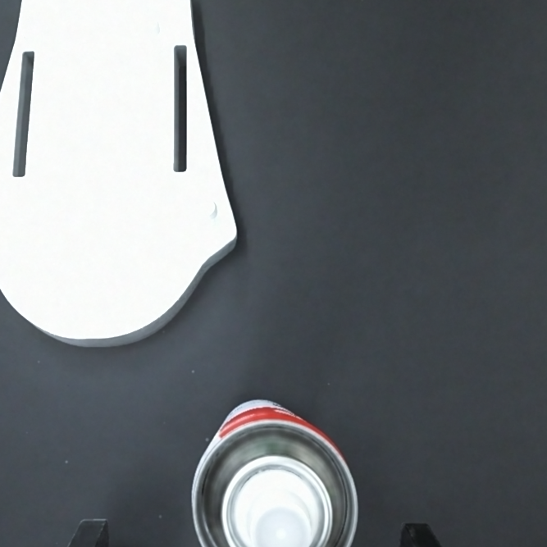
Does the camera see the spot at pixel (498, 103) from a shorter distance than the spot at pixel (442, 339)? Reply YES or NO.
NO

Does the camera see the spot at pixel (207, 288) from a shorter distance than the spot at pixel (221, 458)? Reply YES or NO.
NO

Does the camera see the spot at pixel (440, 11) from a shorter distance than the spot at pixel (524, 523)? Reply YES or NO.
NO

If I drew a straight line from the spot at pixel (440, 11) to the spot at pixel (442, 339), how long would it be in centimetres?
Just about 25.7 centimeters.

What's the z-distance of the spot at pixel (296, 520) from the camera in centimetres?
It's about 9.3 centimeters away.

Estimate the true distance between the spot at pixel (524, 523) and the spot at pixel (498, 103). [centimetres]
Looks like 29.1 centimeters.

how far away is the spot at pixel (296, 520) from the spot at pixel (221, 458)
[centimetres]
About 3.5 centimeters, straight-line.

